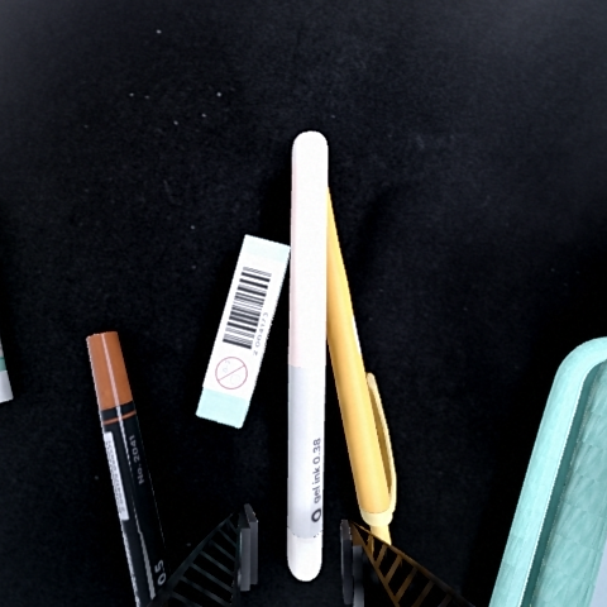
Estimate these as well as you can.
lateral correction for the yellow pen @ <382, 477>:
right: 3.3cm
gap fingertips the marker @ <118, 424>:
6.0cm
the brown cylinder @ <111, 373> distance from fingertips:
7.1cm
